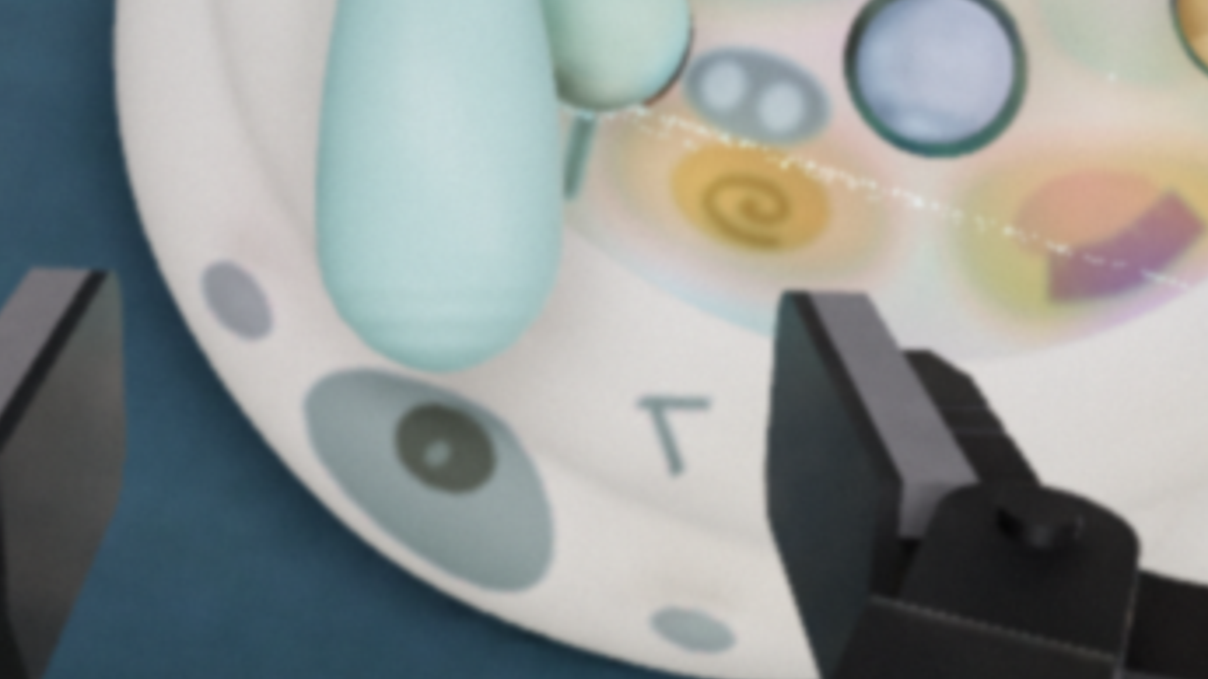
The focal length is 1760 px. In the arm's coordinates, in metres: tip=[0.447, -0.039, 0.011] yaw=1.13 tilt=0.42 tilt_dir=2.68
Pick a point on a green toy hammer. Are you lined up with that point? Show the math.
Green toy hammer: at (467, 64)
Spot straight below the gripper: (446, 380)
Offset right in the picture ≈ 0.001 m
Offset up in the picture ≈ 0.037 m
Picture right, in the arm's axes = (cos(yaw), sin(yaw)) = (cos(1.13), sin(1.13)) = (0.427, 0.904)
Picture up, in the arm's axes = (-sin(yaw), cos(yaw)) = (-0.904, 0.427)
Move = offset right × picture right + offset up × picture up = 0.001 × (0.427, 0.904) + 0.037 × (-0.904, 0.427) = (-0.033, 0.017) m
Goal = tip + move = (0.447, -0.039) + (-0.033, 0.017) = (0.414, -0.022) m
Distance to move = √((-0.033)² + 0.017²) = 0.037 m
Lined up (within 0.02 m)? 0.037 ≥ 0.02, so no
